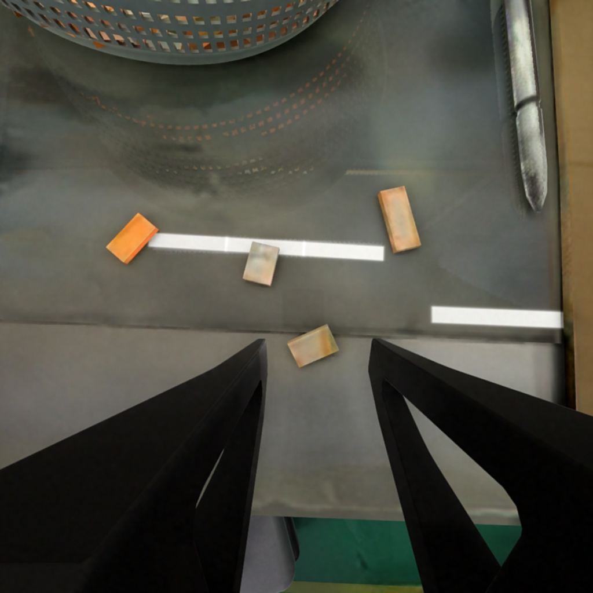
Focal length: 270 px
With respect to the fingers, the orange rectangular block at (134, 236) is located on the left.
With respect to the fingers, the silver pen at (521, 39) is located on the right.
With respect to the fingers, pixel (81, 35) is located on the left.
With respect to the fingers, pixel (571, 119) is located on the right.
With respect to the fingers, pixel (269, 271) is located on the left.
